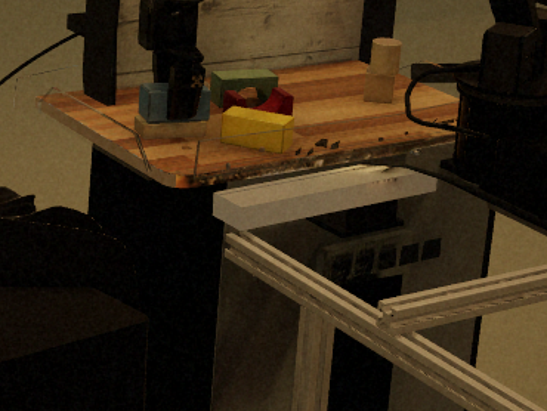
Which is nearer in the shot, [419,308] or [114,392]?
[419,308]

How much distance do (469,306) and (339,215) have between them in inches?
9.37

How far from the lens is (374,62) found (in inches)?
67.36

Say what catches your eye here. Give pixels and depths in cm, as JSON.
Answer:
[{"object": "blue rectangular block", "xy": [150, 93], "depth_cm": 154.8}]

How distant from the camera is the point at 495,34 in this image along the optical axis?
1.37 m

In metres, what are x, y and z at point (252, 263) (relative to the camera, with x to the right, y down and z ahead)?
(-0.017, 0.046, 1.361)

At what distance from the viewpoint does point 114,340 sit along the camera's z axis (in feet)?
4.26

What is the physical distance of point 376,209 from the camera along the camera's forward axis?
1.45 meters

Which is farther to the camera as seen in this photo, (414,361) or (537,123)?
(537,123)

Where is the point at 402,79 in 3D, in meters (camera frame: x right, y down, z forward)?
(0.135, -0.132, 1.812)

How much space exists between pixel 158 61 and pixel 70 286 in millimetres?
292

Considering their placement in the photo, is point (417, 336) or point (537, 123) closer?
point (417, 336)

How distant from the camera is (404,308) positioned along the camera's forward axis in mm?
1214

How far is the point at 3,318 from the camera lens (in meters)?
1.30

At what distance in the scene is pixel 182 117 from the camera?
5.131 feet

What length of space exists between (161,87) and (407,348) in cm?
45.6

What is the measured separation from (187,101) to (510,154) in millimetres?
325

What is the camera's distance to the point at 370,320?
48.82 inches
